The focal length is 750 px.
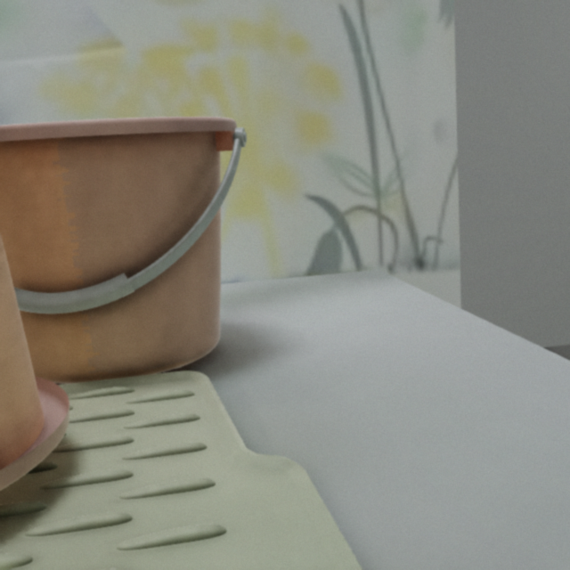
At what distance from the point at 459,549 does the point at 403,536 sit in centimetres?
2.0

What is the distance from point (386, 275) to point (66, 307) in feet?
1.420

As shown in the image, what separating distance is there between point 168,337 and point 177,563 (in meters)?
0.229

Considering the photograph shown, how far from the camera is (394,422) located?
1.227 feet

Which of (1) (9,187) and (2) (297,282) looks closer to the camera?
(1) (9,187)

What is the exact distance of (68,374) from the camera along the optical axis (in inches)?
17.87

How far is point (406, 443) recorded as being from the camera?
34.6cm

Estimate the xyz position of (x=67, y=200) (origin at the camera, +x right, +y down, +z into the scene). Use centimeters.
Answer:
(-12.3, -4.8, 42.6)

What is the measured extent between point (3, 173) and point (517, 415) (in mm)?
309

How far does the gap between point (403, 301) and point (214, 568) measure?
44.2cm

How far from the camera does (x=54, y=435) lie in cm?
30.3

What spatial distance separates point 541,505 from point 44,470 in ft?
0.679

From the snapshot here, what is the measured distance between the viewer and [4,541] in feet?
0.883

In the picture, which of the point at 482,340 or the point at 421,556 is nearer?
the point at 421,556

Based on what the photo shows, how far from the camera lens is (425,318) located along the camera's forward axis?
1.941 ft

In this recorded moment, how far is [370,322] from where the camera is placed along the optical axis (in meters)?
0.588

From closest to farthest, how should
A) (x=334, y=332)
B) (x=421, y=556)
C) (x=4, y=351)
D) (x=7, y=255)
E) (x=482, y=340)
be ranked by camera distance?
(x=421, y=556)
(x=4, y=351)
(x=7, y=255)
(x=482, y=340)
(x=334, y=332)

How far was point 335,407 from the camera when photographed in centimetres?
40.1

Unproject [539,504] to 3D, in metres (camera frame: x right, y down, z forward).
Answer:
(0.095, 0.082, 0.282)

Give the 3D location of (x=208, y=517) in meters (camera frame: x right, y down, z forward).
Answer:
(-0.028, 0.086, 0.278)

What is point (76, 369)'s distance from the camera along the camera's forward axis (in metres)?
0.452

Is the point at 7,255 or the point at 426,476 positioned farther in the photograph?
the point at 7,255

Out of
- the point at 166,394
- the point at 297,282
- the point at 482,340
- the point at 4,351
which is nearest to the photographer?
the point at 4,351
